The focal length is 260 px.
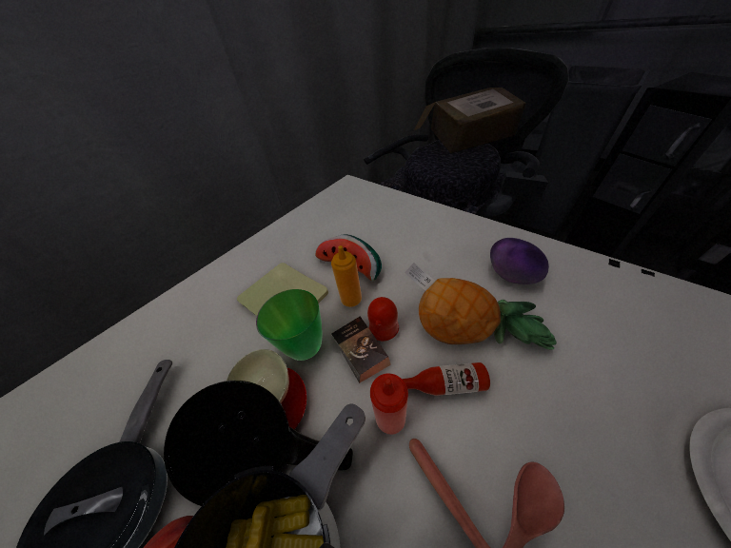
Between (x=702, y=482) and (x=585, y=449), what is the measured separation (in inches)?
3.18

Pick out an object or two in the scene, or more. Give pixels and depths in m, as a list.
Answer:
- pink spoon (536, 498): 0.194 m
- pan (142, 413): 0.306 m
- red ketchup bottle (391, 390): 0.225 m
- toy pineapple (469, 312): 0.309 m

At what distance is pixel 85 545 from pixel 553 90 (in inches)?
56.90

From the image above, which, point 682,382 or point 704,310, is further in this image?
point 704,310

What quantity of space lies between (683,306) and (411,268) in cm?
38.9

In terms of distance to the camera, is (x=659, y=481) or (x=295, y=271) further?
(x=295, y=271)

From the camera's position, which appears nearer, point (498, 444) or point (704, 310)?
point (498, 444)

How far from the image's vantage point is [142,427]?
0.983ft

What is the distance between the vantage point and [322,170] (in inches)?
39.30

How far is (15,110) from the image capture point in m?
0.41

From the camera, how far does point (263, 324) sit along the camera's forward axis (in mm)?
327

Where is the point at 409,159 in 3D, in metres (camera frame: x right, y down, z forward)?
(0.160, -0.414, 0.930)

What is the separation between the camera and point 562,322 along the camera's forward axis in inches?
14.36

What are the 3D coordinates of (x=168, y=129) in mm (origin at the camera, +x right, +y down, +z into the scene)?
(-429, -314, 562)

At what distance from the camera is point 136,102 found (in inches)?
19.81

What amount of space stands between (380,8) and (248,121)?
0.73m

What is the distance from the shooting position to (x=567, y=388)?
30.7cm

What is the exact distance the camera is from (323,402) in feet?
1.05
